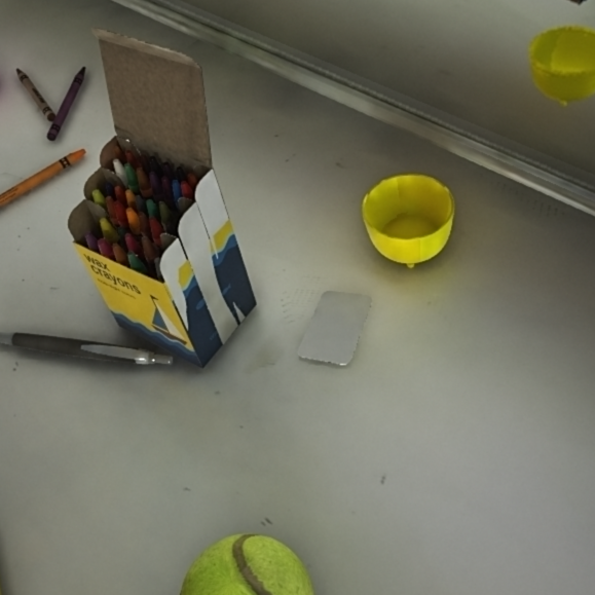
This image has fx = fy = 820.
### Depth to the yellow cup at column 395, row 206, please. Reply in plain English.
The camera is separated from the yellow cup at column 395, row 206 by 550 mm.

### What is the depth value of the spot at pixel column 17, row 558? Reply in plain English.
Seen from the camera, the spot at pixel column 17, row 558 lies at a depth of 453 mm.

### What's the camera's distance to the orange crayon at column 17, row 188? Reply in plain English.
The depth at the orange crayon at column 17, row 188 is 635 mm.

### What's the distance from my viewpoint to the grey rounded rectangle at column 338, row 330? Reply in plain English.
In camera coordinates, the grey rounded rectangle at column 338, row 330 has a depth of 509 mm.

### Could you estimate how far the pen at column 58, row 346 is from the camera? Reply in plain English.
The pen at column 58, row 346 appears at a camera distance of 527 mm.

### Need depth of the spot at pixel column 133, row 517 from the camera. Reply in plain English.
The depth of the spot at pixel column 133, row 517 is 457 mm.

